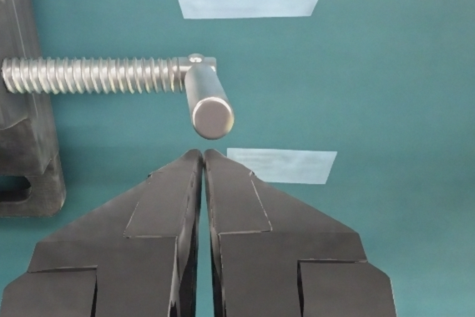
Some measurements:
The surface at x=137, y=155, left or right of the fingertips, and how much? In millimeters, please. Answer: 31 left
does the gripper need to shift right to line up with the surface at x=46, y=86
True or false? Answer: False.
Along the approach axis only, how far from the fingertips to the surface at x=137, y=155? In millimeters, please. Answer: 80
